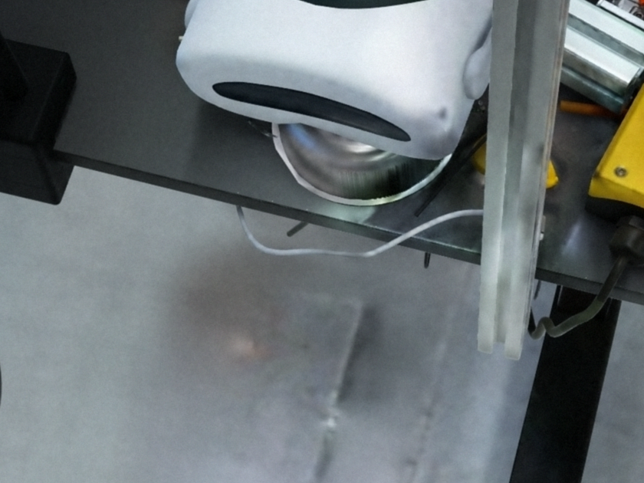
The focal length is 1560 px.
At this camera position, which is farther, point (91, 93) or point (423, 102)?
point (91, 93)

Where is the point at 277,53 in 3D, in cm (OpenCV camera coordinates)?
(-2.5, -10.5, 87.0)

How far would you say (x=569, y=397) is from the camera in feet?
5.29

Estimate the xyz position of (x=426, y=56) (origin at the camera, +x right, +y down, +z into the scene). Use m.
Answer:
(0.057, -0.101, 0.858)

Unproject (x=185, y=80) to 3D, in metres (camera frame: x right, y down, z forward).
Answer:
(-0.081, -0.096, 0.931)

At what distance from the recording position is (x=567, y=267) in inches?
37.71

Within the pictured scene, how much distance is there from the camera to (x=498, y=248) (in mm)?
875

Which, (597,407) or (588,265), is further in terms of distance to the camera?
(597,407)

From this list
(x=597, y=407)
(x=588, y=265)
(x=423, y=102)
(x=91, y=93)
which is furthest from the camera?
(x=597, y=407)

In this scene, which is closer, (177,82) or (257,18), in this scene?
(257,18)

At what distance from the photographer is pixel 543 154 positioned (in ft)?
2.50

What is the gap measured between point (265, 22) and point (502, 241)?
0.595 feet

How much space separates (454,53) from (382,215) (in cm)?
14.5

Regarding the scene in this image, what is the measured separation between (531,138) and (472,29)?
143mm

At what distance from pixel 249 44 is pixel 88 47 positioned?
19.5 cm

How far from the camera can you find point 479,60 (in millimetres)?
872

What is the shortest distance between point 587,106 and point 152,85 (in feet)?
0.92

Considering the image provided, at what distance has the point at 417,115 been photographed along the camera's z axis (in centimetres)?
85.7

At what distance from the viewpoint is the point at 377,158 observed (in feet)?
3.09

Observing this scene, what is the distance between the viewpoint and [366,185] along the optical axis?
3.153ft

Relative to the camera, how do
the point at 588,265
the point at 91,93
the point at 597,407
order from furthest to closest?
the point at 597,407, the point at 91,93, the point at 588,265

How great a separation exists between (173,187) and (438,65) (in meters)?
0.22

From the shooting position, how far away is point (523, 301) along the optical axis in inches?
36.75
